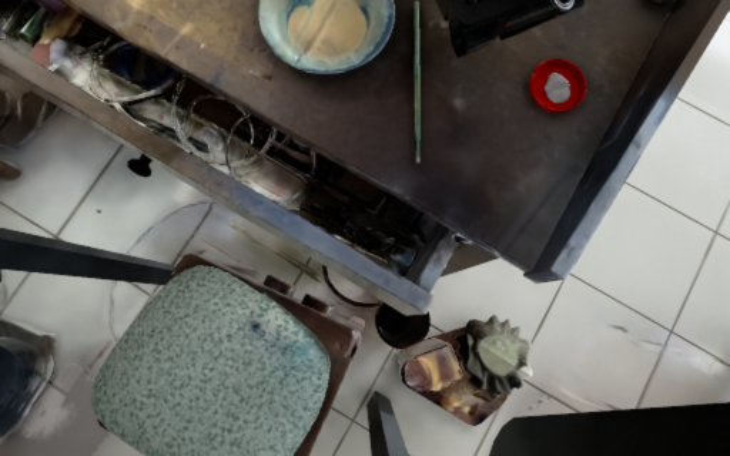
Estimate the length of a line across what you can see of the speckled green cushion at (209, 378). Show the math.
Actual span: about 31.9 cm
Endpoints: (128, 327), (303, 438)
Span in pixels = sqrt((303 - 128)^2 + (438 - 327)^2) = 207 px
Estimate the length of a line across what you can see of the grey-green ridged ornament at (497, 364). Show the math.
Actual span: about 16.4 cm
Endpoints: (485, 322), (507, 396)
Span in pixels = sqrt((507 - 485)^2 + (396 - 322)^2) = 77 px
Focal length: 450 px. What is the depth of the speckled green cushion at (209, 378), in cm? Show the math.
Distance from the camera = focal length * actual span / span in pixels = 450 * 31.9 / 207 = 69.3 cm
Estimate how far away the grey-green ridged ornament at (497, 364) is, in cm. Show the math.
Distance from the camera = focal length * actual span / span in pixels = 450 * 16.4 / 77 = 95.8 cm
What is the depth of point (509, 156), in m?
0.415
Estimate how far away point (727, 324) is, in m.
1.196
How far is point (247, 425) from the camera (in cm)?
66.4
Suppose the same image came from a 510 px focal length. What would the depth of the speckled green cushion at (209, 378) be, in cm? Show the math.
Distance from the camera = focal length * actual span / span in pixels = 510 * 31.9 / 207 = 78.6 cm
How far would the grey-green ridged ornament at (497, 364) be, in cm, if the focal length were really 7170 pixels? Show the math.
Distance from the camera = focal length * actual span / span in pixels = 7170 * 16.4 / 77 = 1527.1 cm
